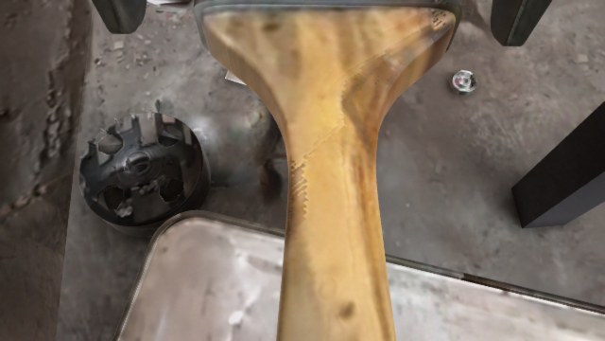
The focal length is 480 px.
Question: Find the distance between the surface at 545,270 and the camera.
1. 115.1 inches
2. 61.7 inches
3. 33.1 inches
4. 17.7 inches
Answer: 4

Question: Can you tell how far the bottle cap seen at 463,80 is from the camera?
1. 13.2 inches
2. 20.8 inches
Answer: 2

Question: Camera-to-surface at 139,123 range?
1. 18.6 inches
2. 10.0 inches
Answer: 1

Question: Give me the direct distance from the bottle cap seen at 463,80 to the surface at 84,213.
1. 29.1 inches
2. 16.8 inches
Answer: 2

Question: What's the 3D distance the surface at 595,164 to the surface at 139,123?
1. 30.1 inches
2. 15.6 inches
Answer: 2

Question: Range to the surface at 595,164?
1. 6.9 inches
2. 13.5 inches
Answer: 2

